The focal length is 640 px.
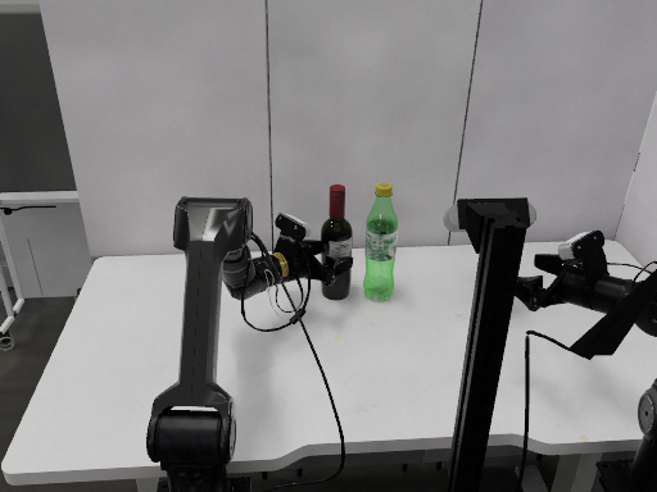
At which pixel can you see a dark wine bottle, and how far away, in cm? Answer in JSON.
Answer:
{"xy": [334, 246], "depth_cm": 122.0}

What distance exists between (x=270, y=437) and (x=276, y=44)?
0.722 metres

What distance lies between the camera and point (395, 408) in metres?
1.028

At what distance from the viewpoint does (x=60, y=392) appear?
1.054 meters

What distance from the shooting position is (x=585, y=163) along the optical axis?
1408 mm

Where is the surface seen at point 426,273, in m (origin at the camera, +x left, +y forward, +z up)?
(-0.210, 1.375, -0.059)

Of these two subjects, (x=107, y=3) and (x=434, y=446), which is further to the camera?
(x=107, y=3)

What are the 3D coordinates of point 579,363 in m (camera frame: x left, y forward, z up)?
(-0.440, 1.125, -0.206)

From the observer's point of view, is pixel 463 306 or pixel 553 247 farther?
pixel 553 247

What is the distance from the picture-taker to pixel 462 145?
135.7cm

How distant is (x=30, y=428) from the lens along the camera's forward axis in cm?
98.5

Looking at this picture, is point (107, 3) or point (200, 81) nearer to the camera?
point (107, 3)

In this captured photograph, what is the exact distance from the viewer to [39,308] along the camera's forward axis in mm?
2534

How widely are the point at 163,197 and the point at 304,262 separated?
0.390 meters

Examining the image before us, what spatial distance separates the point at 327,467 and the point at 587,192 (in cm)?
102.3

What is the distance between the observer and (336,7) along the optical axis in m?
1.198

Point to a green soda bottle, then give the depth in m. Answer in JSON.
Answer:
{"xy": [380, 222], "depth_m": 1.193}

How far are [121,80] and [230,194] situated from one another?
1.029 feet

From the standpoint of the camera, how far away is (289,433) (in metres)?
0.979
